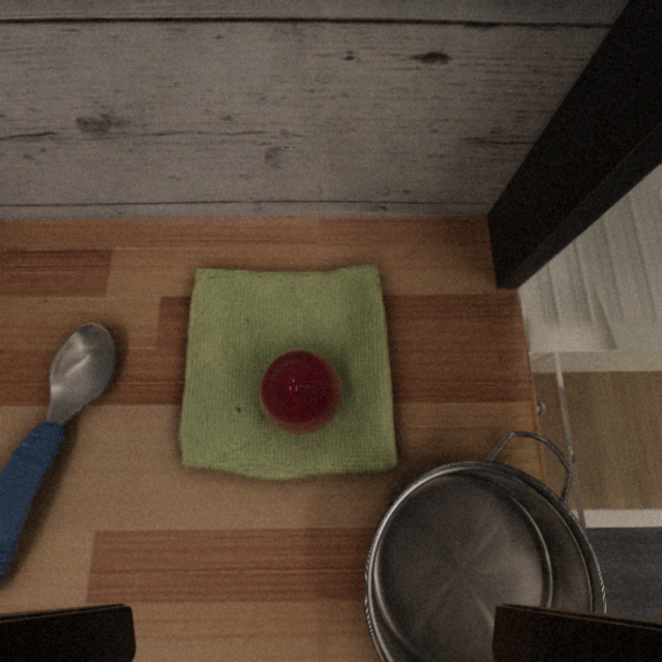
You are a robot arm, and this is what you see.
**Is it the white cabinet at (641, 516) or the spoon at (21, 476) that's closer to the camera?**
When the white cabinet at (641, 516) and the spoon at (21, 476) are compared by distance to the camera, the closer is the spoon.

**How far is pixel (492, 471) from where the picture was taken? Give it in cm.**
Relative to the camera, pixel (492, 471) sits at a depth of 18.9 cm.

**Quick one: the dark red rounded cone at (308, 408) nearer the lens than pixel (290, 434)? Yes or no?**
Yes

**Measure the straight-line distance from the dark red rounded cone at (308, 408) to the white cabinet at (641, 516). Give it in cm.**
The white cabinet at (641, 516) lies at a distance from the dark red rounded cone at (308, 408) of about 29.9 cm.

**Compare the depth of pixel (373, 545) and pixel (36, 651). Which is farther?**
Checking pixel (373, 545) against pixel (36, 651), the farther from the camera turns out to be pixel (373, 545).

